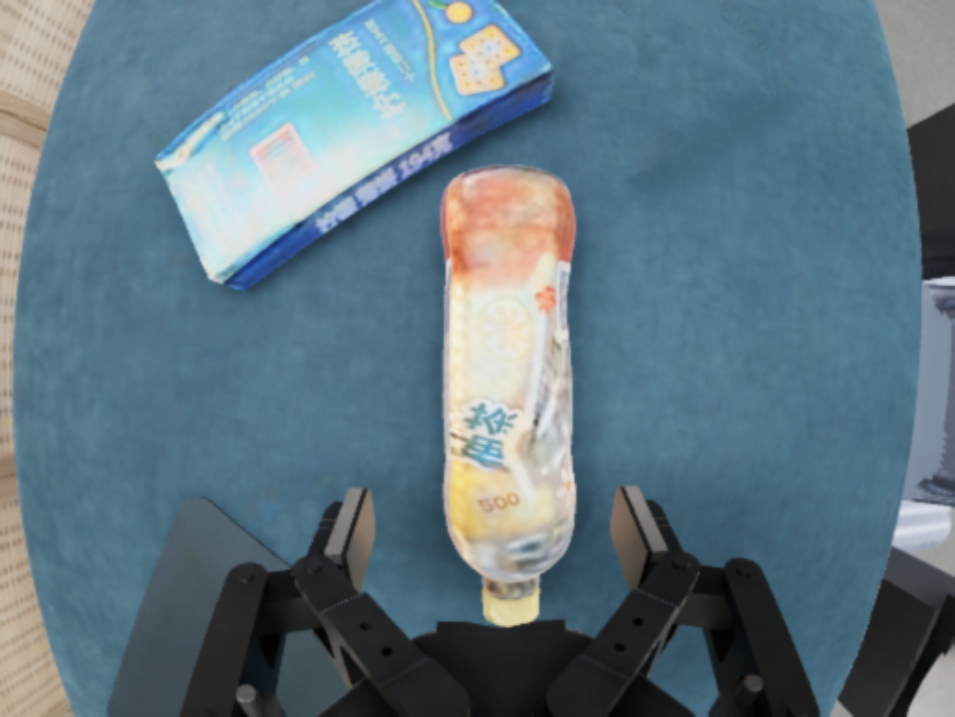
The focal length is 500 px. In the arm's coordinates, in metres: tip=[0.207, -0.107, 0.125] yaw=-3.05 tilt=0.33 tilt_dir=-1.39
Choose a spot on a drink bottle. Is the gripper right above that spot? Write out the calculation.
Drink bottle: at (491, 236)
Going straight down, the gripper lands at: (493, 477)
Gap right in the picture ~ -0.001 m
Gap up in the picture ~ 0.101 m
Picture right, in the arm's axes = (cos(yaw), sin(yaw)) = (cos(-3.05), sin(-3.05)) = (-0.996, -0.091)
Picture up, in the arm's axes = (-sin(yaw), cos(yaw)) = (0.091, -0.996)
Move = gap right * picture right + gap up * picture up = -0.001 * (-0.996, -0.091) + 0.101 * (0.091, -0.996) = (0.010, -0.101) m
Target = tip + move = (0.207, -0.107) + (0.010, -0.101) = (0.217, -0.208) m
Distance to move = sqrt(0.010**2 + (-0.101)**2) = 0.101 m
Lined up (within 0.02 m)? 0.101 >= 0.02, so no
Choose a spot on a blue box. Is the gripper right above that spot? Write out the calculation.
Blue box: at (332, 120)
Going straight down, the gripper lands at: (493, 477)
Gap right in the picture ~ -0.083 m
Gap up in the picture ~ 0.174 m
Picture right, in the arm's axes = (cos(yaw), sin(yaw)) = (cos(-3.05), sin(-3.05)) = (-0.996, -0.091)
Picture up, in the arm's axes = (-sin(yaw), cos(yaw)) = (0.091, -0.996)
Move = gap right * picture right + gap up * picture up = -0.083 * (-0.996, -0.091) + 0.174 * (0.091, -0.996) = (0.099, -0.166) m
Target = tip + move = (0.207, -0.107) + (0.099, -0.166) = (0.306, -0.273) m
Distance to move = sqrt(0.099**2 + (-0.166)**2) = 0.193 m
Lined up (within 0.02 m)? 0.193 >= 0.02, so no
